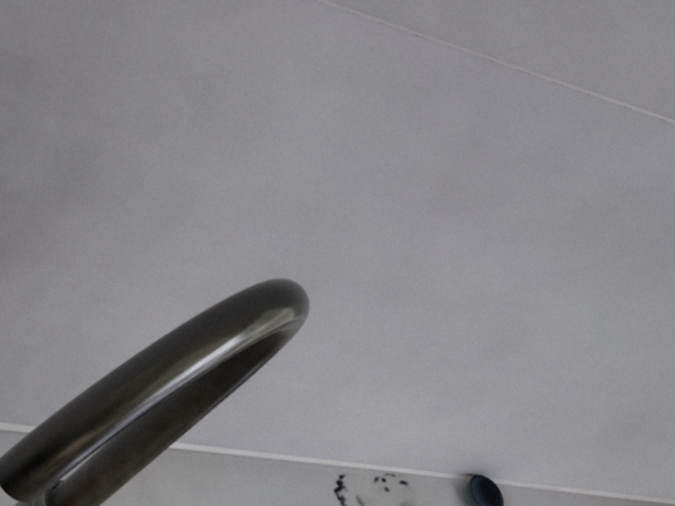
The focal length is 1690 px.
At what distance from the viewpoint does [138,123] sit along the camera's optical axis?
0.85 m

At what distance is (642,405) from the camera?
52.12 inches

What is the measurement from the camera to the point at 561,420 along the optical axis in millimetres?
1307

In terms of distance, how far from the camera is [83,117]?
0.84 meters

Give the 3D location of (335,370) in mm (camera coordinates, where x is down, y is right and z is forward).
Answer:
(80, -2, 1140)

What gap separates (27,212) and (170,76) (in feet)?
0.40

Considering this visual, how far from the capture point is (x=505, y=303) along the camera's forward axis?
1121 millimetres

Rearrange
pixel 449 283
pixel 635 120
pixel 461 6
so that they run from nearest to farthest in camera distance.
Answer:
pixel 461 6 < pixel 635 120 < pixel 449 283

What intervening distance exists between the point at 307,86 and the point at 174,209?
0.12 meters

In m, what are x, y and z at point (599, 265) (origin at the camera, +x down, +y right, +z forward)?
(0.008, 0.172, 1.110)

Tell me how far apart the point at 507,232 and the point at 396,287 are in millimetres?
79

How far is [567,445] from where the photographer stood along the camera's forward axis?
1.35 metres

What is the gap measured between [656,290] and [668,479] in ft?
1.20

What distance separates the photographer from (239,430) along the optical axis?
1.18 meters

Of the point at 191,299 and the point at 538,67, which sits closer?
the point at 538,67

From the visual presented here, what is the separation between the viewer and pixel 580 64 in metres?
0.91

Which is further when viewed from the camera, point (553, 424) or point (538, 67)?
point (553, 424)
